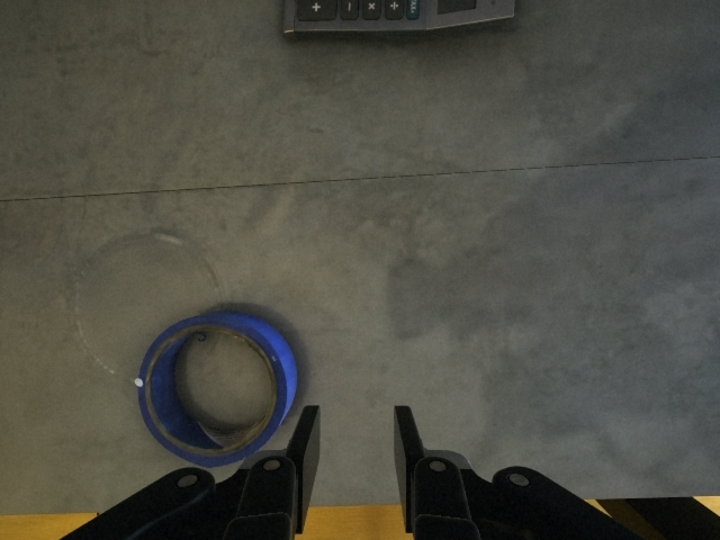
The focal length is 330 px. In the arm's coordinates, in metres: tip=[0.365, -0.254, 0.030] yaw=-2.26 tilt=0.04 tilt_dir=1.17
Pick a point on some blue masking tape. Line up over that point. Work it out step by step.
Blue masking tape: pixel (160, 410)
Where the gripper would land: (362, 360)
Offset right in the picture ~ -0.128 m
Offset up in the picture ~ -0.027 m
Picture right, in the arm's axes = (cos(yaw), sin(yaw)) = (cos(-2.26), sin(-2.26)) = (-0.636, -0.772)
Picture up, in the arm's axes = (-sin(yaw), cos(yaw)) = (0.772, -0.636)
Move = offset right * picture right + offset up * picture up = -0.128 * (-0.636, -0.772) + (-0.027) * (0.772, -0.636) = (0.061, 0.116) m
New position = tip + move = (0.365, -0.254) + (0.061, 0.116) = (0.426, -0.138) m
Distance to move = sqrt(0.061**2 + 0.116**2) = 0.131 m
Lined up before moving (within 0.02 m)? 0.131 >= 0.02, so no
